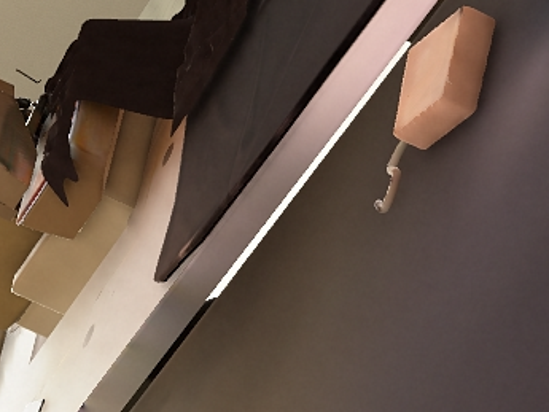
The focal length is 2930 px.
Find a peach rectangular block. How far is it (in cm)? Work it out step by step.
Pixel: (433, 86)
Edges: (426, 147), (458, 9)
Size in pixels = sqrt((458 - 426)^2 + (147 - 9)^2) = 142 px
Physical size: about 10.8 cm
Depth = focal length * physical size / size in pixels = 2930 * 10.8 / 142 = 222.8 cm
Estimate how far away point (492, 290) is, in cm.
198.9
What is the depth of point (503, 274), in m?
1.981
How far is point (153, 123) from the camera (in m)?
3.134
